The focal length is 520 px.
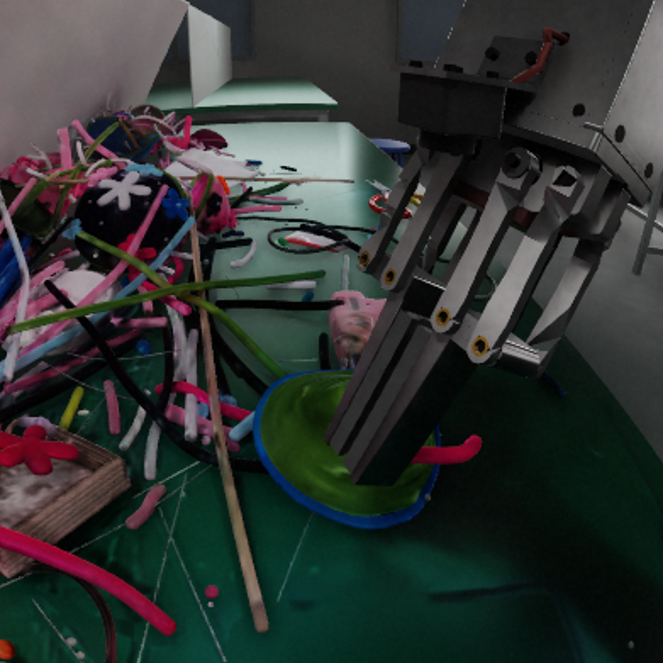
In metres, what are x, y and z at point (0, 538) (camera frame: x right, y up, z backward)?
(-0.134, -0.081, -0.170)

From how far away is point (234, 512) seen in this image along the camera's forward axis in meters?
0.257

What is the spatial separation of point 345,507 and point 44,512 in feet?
0.506

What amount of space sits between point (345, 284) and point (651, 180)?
1.118 ft

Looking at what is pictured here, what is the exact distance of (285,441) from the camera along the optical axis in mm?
284

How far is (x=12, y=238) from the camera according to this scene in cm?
42.4

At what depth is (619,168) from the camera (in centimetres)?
13.1

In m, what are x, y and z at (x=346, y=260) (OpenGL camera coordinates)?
(0.016, 0.073, -0.530)

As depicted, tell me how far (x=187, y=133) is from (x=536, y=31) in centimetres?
93.5

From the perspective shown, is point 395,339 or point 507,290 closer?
point 507,290

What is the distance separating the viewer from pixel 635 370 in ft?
5.895

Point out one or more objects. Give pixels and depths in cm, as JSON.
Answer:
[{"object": "crossed green pipe cleaner", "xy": [214, 284], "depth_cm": 42.6}, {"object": "long wooden skewer", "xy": [226, 480], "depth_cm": 27.6}]

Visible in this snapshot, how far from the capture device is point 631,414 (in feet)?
5.117

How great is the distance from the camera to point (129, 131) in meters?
0.915

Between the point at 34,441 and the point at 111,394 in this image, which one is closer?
the point at 34,441

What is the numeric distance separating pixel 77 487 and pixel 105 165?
46.2 centimetres

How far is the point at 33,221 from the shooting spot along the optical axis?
53.3 centimetres

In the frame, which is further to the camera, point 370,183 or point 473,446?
point 370,183
